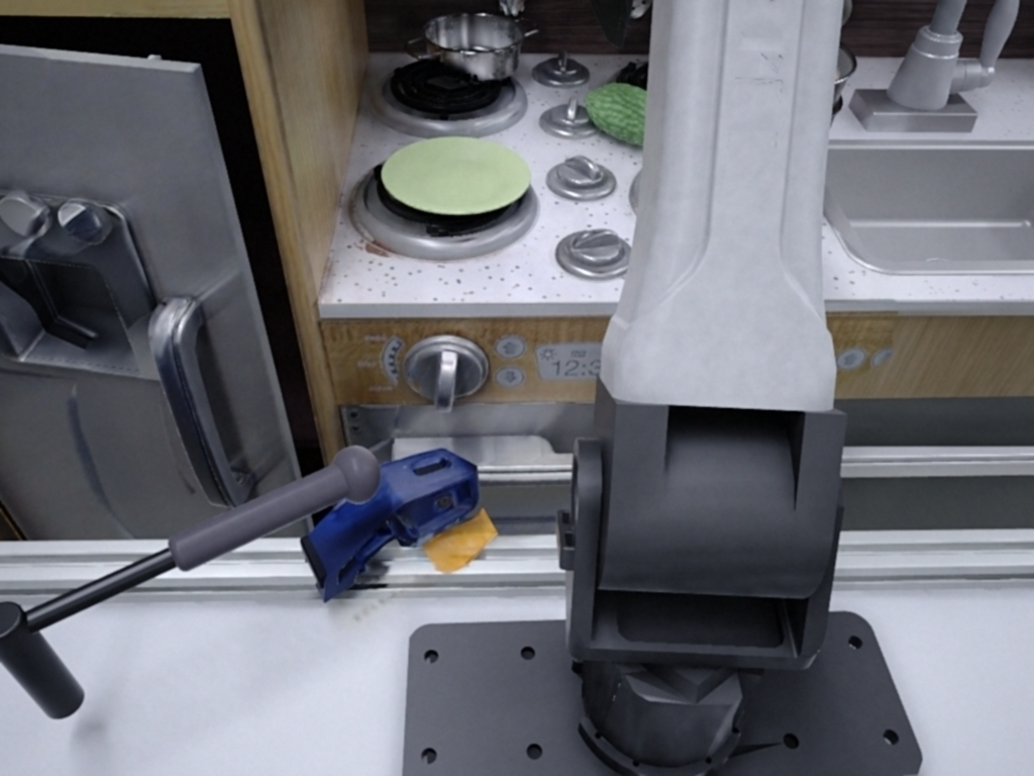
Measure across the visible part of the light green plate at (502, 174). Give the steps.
Real span ≈ 10.0 cm
Opposite edges: (381, 175), (530, 175)
Span in the image = 530 - 381 = 149 px
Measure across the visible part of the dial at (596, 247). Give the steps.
Real span ≈ 3.4 cm
Opposite edges: (568, 247), (621, 247)
Span in the image = 621 - 568 = 53 px
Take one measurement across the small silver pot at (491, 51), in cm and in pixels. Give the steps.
Real span ≈ 8.9 cm
Opposite edges: (410, 41), (519, 53)
Span in the image = √((519 - 410)² + (53 - 41)²) = 110 px
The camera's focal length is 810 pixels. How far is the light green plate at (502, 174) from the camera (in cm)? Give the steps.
Distance from the camera = focal length × real span / span in the image = 810 × 10.0 / 149 = 54.4 cm
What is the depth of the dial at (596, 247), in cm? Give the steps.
Distance from the camera = focal length × real span / span in the image = 810 × 3.4 / 53 = 52.0 cm
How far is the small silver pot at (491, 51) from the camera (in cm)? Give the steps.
Distance from the camera = focal length × real span / span in the image = 810 × 8.9 / 110 = 65.5 cm
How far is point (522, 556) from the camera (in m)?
0.36
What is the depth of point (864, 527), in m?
0.69
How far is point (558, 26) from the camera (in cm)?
73.9
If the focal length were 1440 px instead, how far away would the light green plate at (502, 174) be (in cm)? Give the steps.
Distance from the camera = focal length × real span / span in the image = 1440 × 10.0 / 149 = 96.6 cm
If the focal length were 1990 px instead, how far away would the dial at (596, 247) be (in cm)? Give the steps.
Distance from the camera = focal length × real span / span in the image = 1990 × 3.4 / 53 = 127.7 cm
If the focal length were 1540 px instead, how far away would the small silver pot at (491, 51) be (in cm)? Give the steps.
Distance from the camera = focal length × real span / span in the image = 1540 × 8.9 / 110 = 124.6 cm
